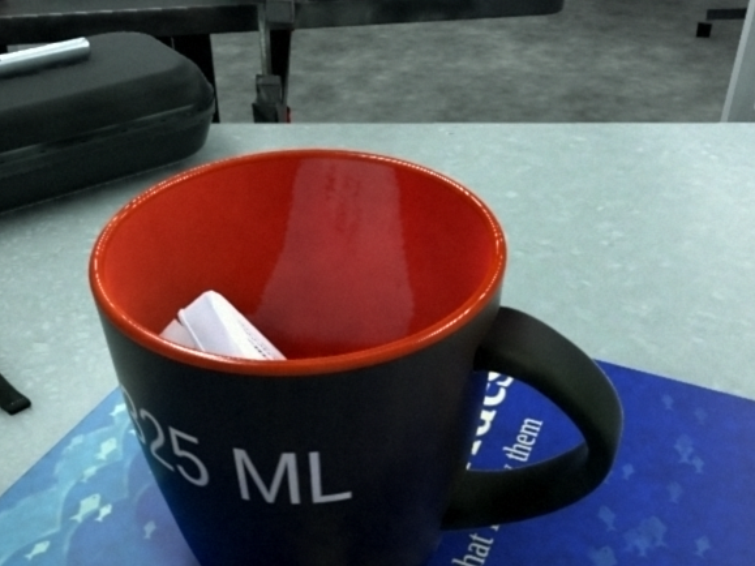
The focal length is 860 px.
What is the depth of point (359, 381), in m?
0.15
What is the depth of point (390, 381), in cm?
15.8
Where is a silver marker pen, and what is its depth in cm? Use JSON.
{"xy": [33, 59], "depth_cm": 44.9}
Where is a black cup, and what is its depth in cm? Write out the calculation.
Pixel: (295, 245)
Opposite edges: (246, 155), (439, 544)
Apparent size = sqrt((439 - 246)^2 + (544 - 155)^2) = 434 px
Real size ≈ 10.7 cm
Depth = focal length * real size / apparent size = 860 * 10.7 / 434 = 21.2 cm
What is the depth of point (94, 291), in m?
0.17
